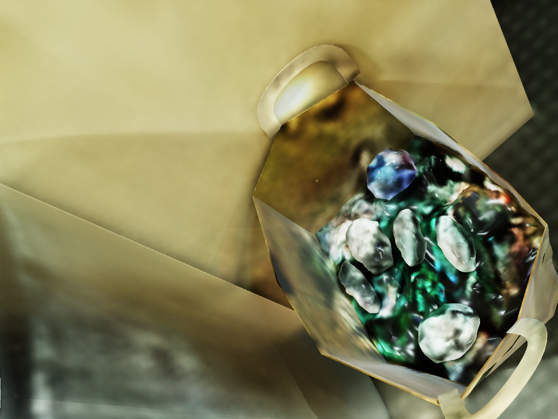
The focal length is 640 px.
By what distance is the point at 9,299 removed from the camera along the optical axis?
16.18 inches

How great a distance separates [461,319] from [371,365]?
0.104m

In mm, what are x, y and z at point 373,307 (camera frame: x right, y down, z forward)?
(110, 114, 743)

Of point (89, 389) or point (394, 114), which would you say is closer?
point (89, 389)

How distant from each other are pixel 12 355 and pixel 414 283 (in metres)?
0.451

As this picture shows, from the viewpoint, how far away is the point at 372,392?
2.960 ft

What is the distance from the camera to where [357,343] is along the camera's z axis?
2.289 feet

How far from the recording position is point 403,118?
74.7cm

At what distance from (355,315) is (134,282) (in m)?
0.303

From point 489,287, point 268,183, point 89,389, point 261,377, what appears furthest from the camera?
point 268,183

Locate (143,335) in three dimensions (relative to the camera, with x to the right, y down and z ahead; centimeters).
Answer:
(-10.9, 10.1, 51.2)

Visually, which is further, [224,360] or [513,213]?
[513,213]

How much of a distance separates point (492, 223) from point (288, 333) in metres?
0.275

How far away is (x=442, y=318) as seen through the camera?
667 mm

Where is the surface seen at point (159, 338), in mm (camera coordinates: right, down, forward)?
(-99, 106, 529)

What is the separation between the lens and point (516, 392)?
1.598 feet

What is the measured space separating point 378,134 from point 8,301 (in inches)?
19.49

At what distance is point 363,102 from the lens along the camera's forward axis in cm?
72.6

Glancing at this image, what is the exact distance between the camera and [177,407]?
0.500m

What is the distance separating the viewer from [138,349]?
496mm

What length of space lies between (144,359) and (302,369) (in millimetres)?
289

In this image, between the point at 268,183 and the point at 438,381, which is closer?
the point at 438,381

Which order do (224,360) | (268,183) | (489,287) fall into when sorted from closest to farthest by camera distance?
(224,360) → (489,287) → (268,183)
